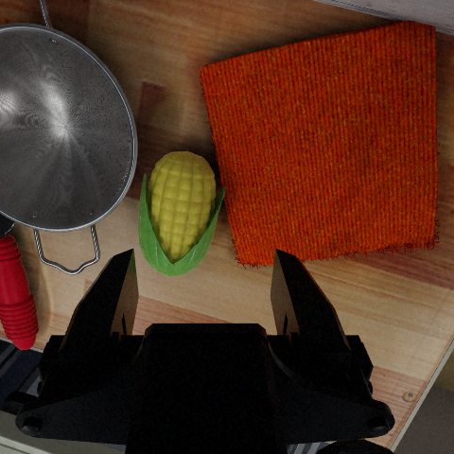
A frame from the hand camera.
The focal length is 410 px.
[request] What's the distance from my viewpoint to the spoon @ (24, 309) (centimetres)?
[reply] 26 cm
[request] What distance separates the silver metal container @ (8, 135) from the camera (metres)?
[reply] 0.22 m
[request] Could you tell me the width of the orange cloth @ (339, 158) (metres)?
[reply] 0.10 m
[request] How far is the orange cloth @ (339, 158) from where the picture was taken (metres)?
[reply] 0.20 m
